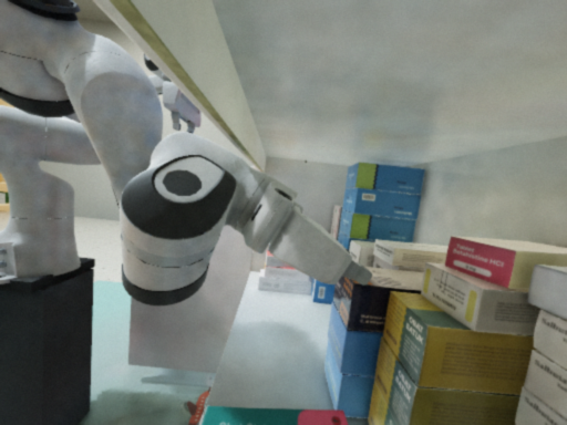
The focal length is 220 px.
Distance (the point at [453, 423], the bright blue box at [350, 394]) (centimeters) ... 11.4
the bright blue box at [350, 394] depth from viewpoint (centimeters) ... 28.5
depth at the point at [453, 423] (centimeters) ... 20.7
the point at [353, 223] range from camera (centimeters) ... 54.7
the point at [481, 251] depth from viewpoint (centimeters) ... 21.8
the point at [462, 420] camera depth (centimeters) ... 20.7
3D dist the point at [323, 288] to the point at [481, 251] (centimeters) ... 40.6
